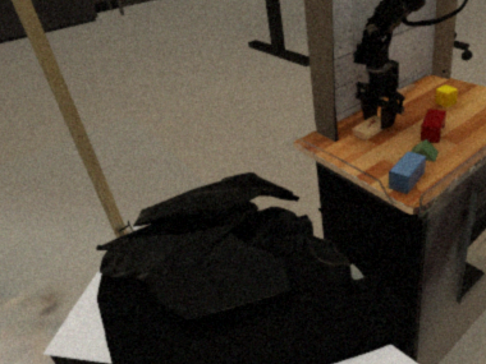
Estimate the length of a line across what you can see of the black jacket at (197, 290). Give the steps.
True size: about 29.7 cm
Opposite edges: (99, 310), (347, 260)
Size in the image = sqrt((347 - 99)^2 + (310 - 260)^2) = 253 px
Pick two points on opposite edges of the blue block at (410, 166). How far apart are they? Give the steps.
True size: about 6.7 cm
Opposite edges: (392, 190), (420, 154)
Size in the image = sqrt((420 - 392)^2 + (190 - 154)^2) = 46 px
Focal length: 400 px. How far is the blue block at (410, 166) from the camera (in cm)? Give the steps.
Depth = focal length * true size / size in the image = 400 * 6.7 / 46 = 58.3 cm
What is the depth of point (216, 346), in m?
0.402
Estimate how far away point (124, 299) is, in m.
0.475
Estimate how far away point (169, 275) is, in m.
0.459
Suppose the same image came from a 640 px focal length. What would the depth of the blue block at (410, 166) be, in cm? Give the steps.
Depth = focal length * true size / size in the image = 640 * 6.7 / 46 = 93.2 cm
